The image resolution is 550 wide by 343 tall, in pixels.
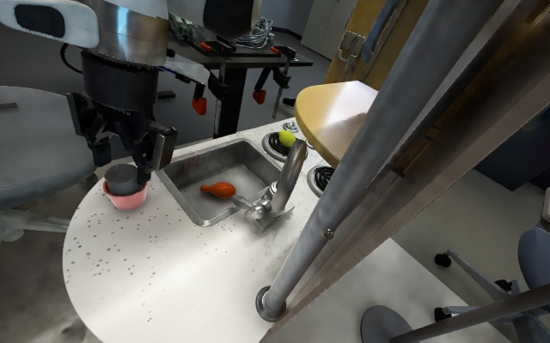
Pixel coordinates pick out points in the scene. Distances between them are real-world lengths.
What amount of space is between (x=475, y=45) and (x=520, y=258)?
43.75 inches

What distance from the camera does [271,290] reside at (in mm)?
271

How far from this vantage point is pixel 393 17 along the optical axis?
322mm

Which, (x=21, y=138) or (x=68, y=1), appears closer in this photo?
(x=68, y=1)

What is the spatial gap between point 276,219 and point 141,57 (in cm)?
30.6

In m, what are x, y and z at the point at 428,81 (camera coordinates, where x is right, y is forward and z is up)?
(0.072, 0.101, 0.042)

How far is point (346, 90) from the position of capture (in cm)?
31.9

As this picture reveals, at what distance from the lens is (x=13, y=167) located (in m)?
0.450

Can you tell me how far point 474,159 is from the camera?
7.7cm

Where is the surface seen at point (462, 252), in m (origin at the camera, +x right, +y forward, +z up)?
(1.164, 1.332, -0.503)

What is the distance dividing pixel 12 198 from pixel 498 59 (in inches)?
41.66

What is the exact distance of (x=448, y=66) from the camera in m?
0.098

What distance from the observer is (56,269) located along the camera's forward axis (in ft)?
2.354

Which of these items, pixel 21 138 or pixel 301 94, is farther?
pixel 21 138

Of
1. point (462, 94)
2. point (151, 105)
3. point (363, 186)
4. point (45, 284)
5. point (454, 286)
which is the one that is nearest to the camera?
point (363, 186)

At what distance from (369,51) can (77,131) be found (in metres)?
0.473

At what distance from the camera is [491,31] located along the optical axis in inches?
3.68
